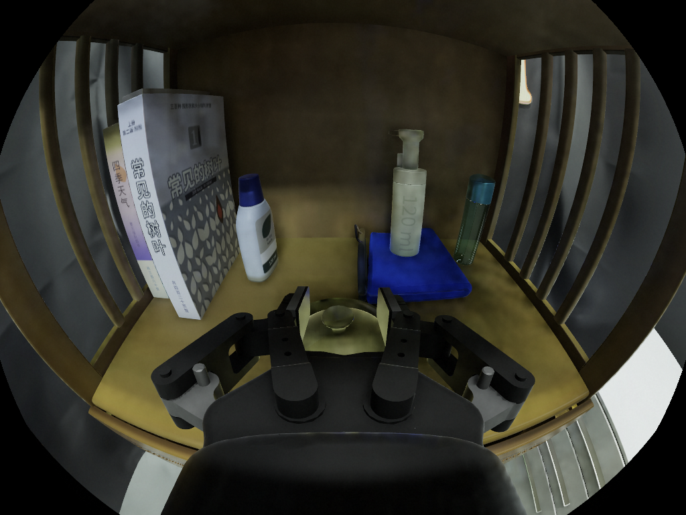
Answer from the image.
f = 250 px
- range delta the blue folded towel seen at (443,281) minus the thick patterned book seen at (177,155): 9.0 cm
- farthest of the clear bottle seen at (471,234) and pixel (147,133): the clear bottle seen at (471,234)
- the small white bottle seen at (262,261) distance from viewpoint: 30.5 cm
